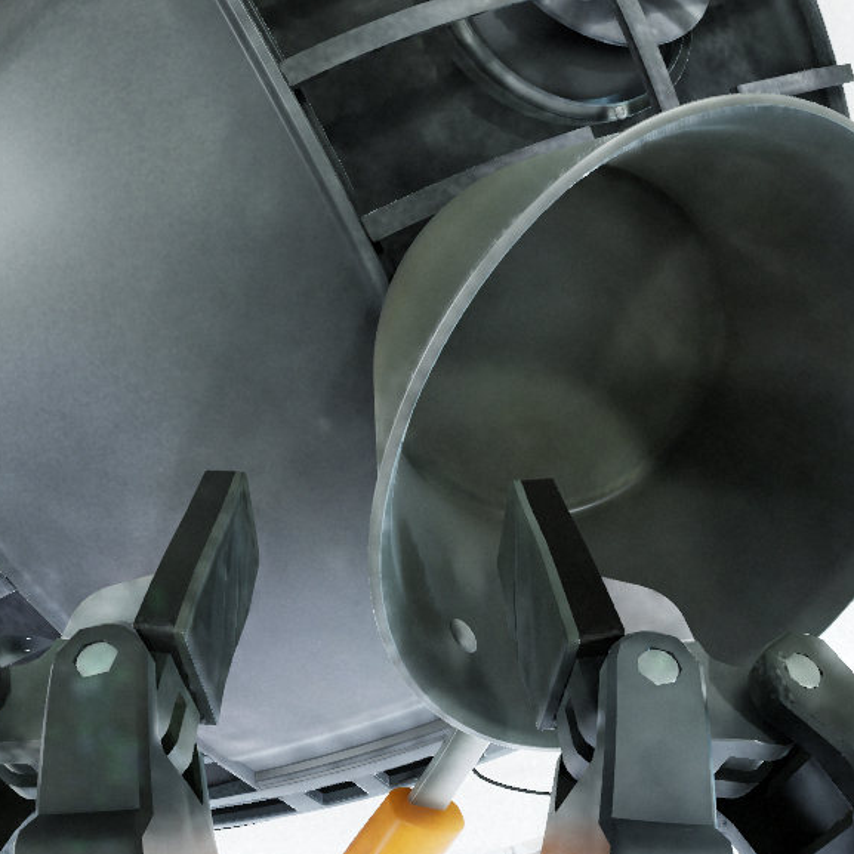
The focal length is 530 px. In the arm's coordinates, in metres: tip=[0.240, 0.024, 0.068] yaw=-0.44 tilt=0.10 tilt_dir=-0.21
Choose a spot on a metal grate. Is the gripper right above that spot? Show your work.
Metal grate: at (626, 6)
Spot straight below the gripper: (350, 341)
Gap right in the image: about 0.099 m
Gap up in the image: about 0.133 m
Image right, in the arm's axes = (cos(yaw), sin(yaw)) = (cos(-0.44), sin(-0.44)) = (0.905, -0.426)
Image up, in the arm's axes = (-sin(yaw), cos(yaw)) = (0.426, 0.905)
Move = gap right * image right + gap up * image up = 0.099 * (0.905, -0.426) + 0.133 * (0.426, 0.905) = (0.146, 0.078) m
New position = tip + move = (0.240, 0.024) + (0.146, 0.078) = (0.386, 0.102) m
Distance to move = sqrt(0.146^2 + 0.078^2) = 0.166 m
Lined up (within 0.02 m)? 0.166 >= 0.02, so no
